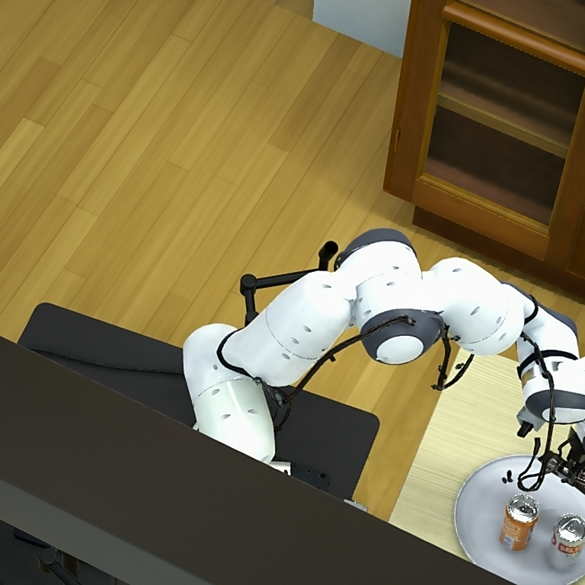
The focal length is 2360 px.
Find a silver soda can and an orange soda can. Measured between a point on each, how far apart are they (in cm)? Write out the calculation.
Silver soda can: pixel (561, 551), depth ≈ 394.3 cm
Orange soda can: pixel (520, 510), depth ≈ 394.1 cm
Gap in the image plane ≈ 9.8 cm
Depth gap = 394.3 − 394.1 = 0.2 cm
Straight-line distance = √(gap in the image plane² + depth gap²) = √(9.8² + 0.2²) = 9.8 cm
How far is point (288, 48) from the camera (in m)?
5.552
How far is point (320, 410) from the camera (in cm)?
406.9
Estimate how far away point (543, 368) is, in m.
3.677
